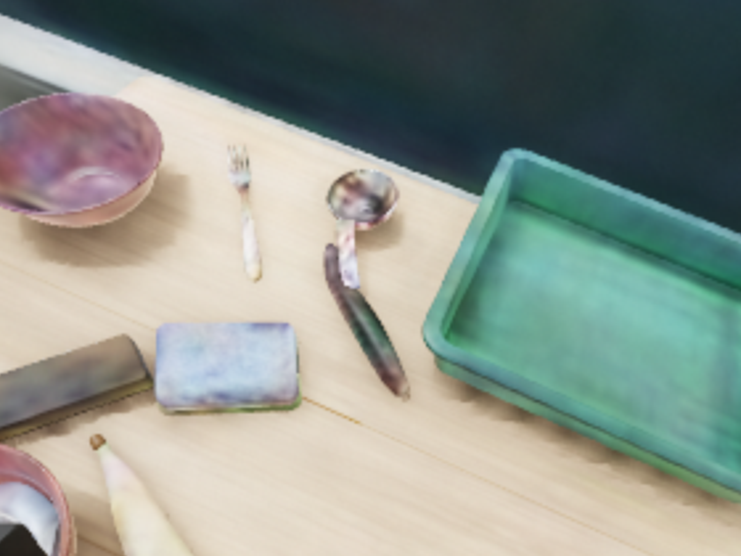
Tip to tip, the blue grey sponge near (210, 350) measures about 11.3 cm.
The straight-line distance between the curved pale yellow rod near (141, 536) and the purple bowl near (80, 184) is 36.5 cm.
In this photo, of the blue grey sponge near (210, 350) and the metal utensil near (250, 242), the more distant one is the metal utensil.
